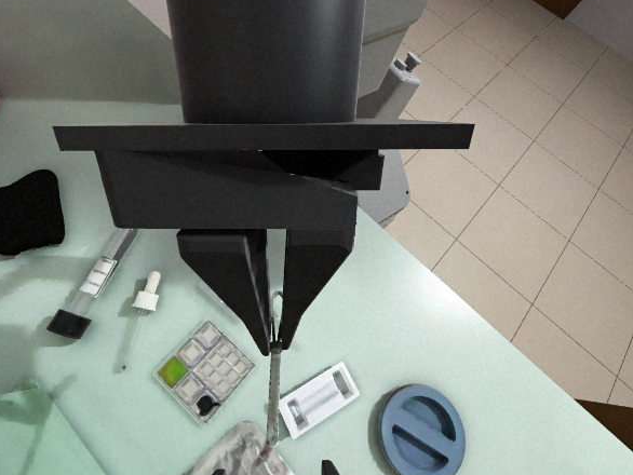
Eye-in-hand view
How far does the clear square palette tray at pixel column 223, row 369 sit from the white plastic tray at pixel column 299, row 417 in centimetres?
9.3 centimeters.

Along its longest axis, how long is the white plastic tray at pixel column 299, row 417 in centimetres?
8.1 centimeters.

